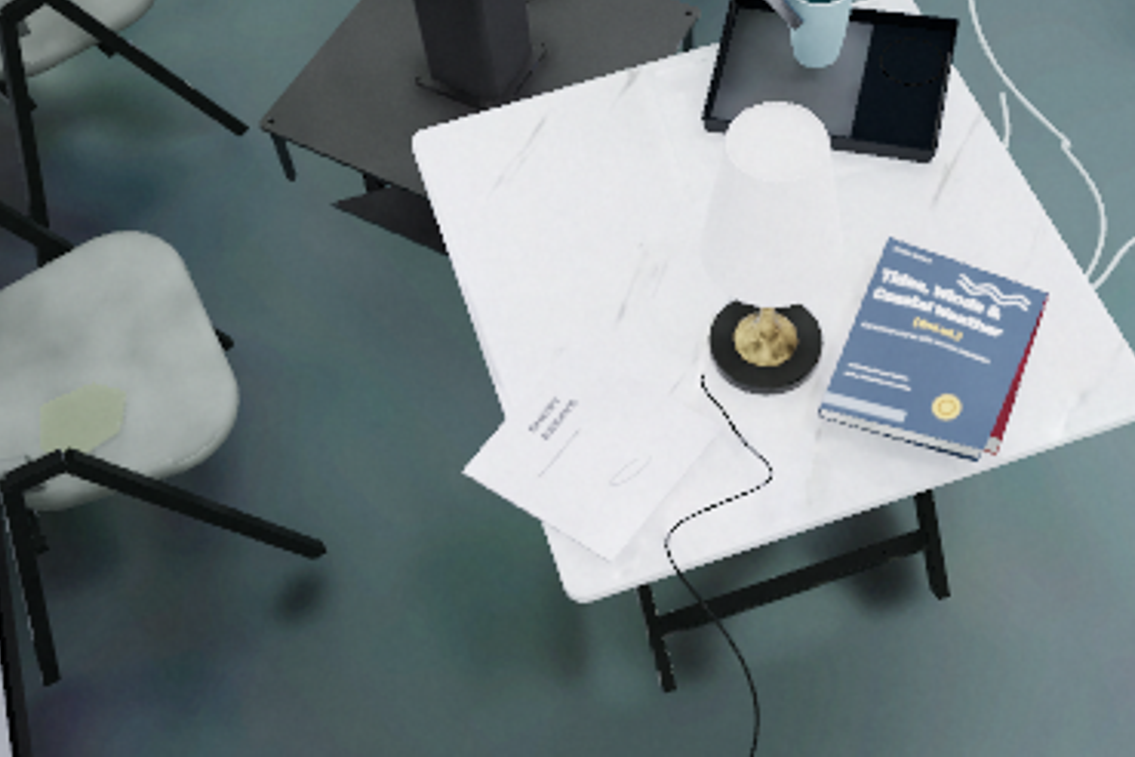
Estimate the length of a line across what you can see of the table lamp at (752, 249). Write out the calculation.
True span ~ 14.9 cm
Endpoints: (698, 249), (842, 249)
Span in pixels = 842 - 698 = 144 px
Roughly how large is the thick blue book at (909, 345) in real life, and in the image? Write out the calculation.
True span ~ 18.2 cm
Endpoints: (854, 323), (1008, 385)
Span in pixels = sqrt((1008 - 854)**2 + (385 - 323)**2) = 166 px
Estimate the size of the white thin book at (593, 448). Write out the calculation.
True span ~ 20.7 cm
Endpoints: (537, 516), (647, 384)
Span in pixels = sqrt((647 - 537)**2 + (516 - 384)**2) = 172 px
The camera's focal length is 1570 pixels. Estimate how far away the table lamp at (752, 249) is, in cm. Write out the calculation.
Depth = focal length * true span / span in pixels = 1570 * 14.9 / 144 = 162.5 cm
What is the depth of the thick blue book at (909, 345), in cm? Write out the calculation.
Depth = focal length * true span / span in pixels = 1570 * 18.2 / 166 = 172.1 cm
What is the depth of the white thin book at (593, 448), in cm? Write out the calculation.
Depth = focal length * true span / span in pixels = 1570 * 20.7 / 172 = 188.9 cm
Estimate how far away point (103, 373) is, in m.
2.285
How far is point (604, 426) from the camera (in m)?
1.812
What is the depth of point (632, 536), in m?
1.740
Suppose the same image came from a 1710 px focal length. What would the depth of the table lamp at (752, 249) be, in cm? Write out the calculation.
Depth = focal length * true span / span in pixels = 1710 * 14.9 / 144 = 176.9 cm
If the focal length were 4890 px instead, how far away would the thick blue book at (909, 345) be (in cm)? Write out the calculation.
Depth = focal length * true span / span in pixels = 4890 * 18.2 / 166 = 536.1 cm
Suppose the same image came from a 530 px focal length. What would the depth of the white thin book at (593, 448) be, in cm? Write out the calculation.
Depth = focal length * true span / span in pixels = 530 * 20.7 / 172 = 63.8 cm
